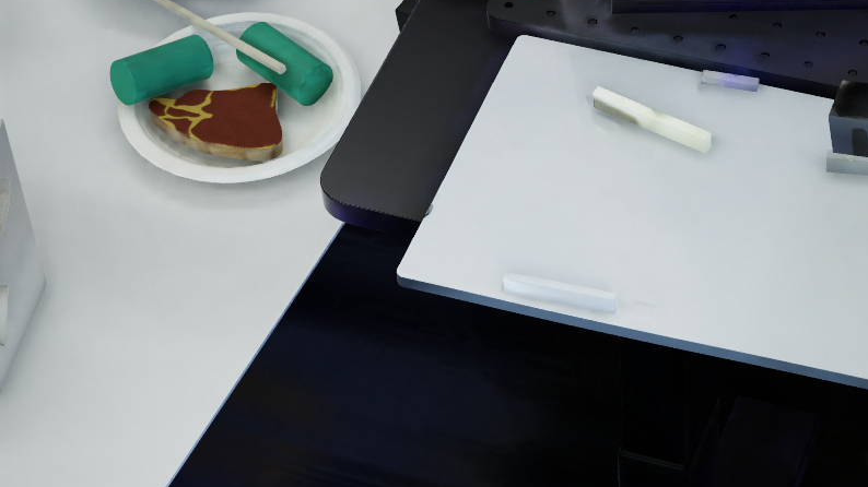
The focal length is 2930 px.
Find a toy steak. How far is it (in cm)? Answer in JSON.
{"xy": [241, 122], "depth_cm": 182.9}
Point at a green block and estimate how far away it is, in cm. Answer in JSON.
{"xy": [130, 74], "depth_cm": 182.6}
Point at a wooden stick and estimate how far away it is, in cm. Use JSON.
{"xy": [255, 51], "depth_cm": 185.0}
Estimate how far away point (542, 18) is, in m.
1.672
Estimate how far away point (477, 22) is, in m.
1.691
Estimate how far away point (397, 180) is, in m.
1.606
